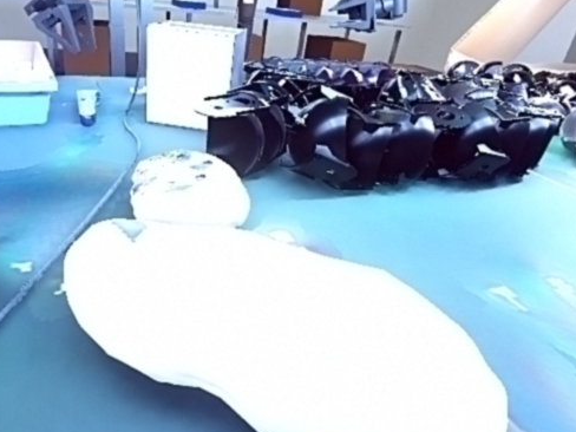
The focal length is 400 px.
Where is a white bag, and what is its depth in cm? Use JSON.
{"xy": [148, 281], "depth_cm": 22.8}
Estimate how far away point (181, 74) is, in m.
0.580
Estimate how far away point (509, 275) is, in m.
0.349
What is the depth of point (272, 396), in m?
0.181
